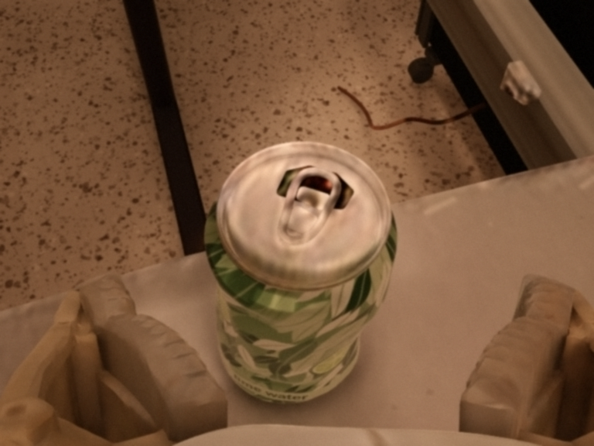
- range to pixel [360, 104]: 149.6 centimeters
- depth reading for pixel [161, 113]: 145.1 centimeters
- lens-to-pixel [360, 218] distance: 19.4 centimeters
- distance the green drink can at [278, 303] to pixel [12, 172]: 139.3 centimeters
